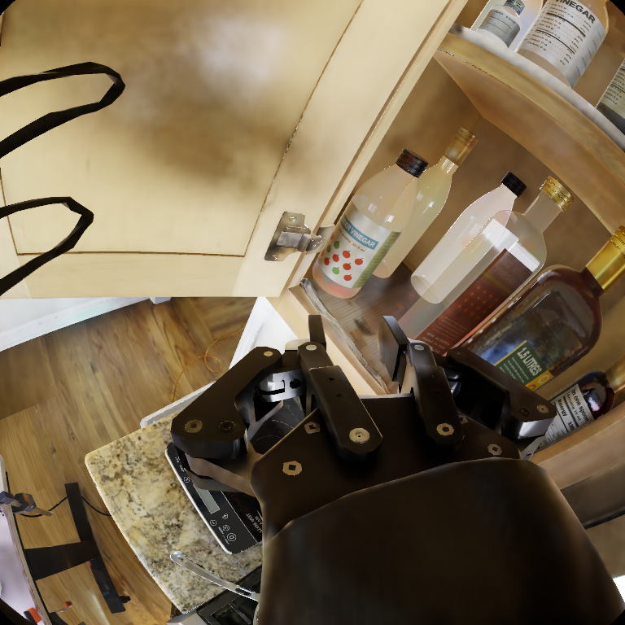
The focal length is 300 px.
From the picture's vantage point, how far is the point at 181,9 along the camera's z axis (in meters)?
0.09

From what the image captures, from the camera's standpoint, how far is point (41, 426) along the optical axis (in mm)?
1025

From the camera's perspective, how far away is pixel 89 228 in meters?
0.18

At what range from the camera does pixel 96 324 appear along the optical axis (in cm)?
154.4

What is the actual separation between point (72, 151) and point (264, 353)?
0.605 feet

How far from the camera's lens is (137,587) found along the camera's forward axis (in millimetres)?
779

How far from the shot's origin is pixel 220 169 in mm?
192

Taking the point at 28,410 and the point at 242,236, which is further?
the point at 28,410

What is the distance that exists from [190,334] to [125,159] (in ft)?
5.96

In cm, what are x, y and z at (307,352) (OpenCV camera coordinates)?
(-0.2, 1.7, 12.3)

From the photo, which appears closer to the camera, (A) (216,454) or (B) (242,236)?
(A) (216,454)

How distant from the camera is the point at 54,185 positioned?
0.456ft

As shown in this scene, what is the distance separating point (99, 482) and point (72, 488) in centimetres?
90.0

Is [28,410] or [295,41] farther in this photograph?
[28,410]

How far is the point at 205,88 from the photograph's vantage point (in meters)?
0.14

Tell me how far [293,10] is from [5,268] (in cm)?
29.4

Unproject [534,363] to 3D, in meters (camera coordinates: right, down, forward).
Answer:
(0.184, 0.042, 0.197)
